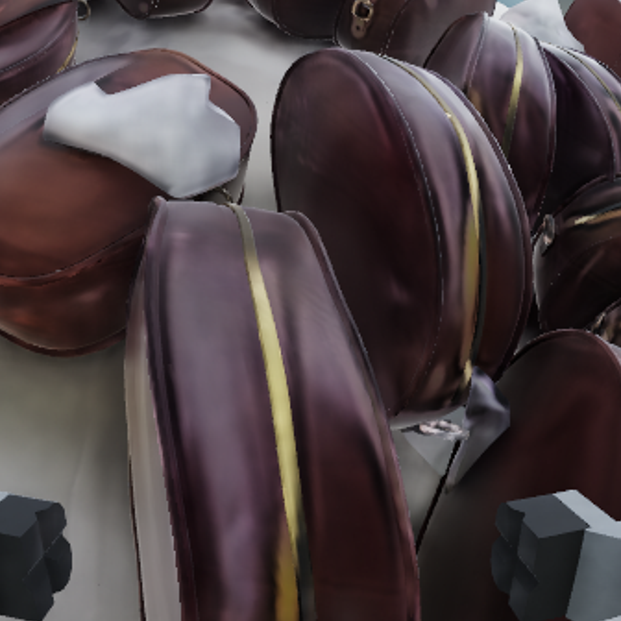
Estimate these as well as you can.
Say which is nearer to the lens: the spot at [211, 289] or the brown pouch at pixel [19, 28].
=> spot at [211, 289]
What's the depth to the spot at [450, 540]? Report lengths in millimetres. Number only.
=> 245
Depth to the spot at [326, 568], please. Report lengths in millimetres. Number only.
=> 138
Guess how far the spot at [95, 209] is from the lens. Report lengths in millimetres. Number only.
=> 245
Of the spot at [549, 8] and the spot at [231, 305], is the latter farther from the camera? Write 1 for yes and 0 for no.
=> 0
